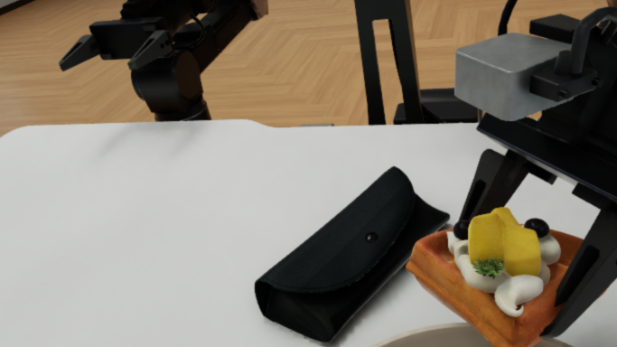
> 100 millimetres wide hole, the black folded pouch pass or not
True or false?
true
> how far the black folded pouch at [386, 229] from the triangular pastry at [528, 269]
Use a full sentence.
The actual distance between the black folded pouch at [386, 229] and the triangular pastry at [528, 269] is close to 169 millimetres.
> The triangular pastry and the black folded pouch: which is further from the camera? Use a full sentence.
Of the two, the triangular pastry and the black folded pouch, the farther is the black folded pouch.
